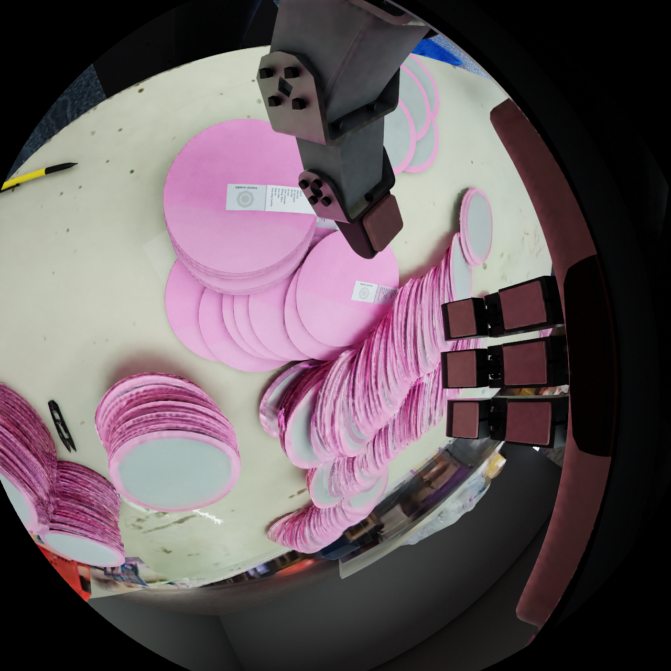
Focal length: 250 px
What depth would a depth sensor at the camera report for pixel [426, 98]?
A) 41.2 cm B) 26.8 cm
B)
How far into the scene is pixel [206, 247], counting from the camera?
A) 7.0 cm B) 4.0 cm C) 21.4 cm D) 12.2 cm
C)
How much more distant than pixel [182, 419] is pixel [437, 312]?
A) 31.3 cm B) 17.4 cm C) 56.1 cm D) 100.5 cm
B)
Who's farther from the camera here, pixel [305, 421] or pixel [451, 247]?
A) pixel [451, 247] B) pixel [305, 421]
A)
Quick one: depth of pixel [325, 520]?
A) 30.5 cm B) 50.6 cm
B)
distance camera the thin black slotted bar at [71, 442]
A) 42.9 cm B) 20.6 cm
B)
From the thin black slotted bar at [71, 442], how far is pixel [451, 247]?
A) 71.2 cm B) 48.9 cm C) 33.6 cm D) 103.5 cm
A)
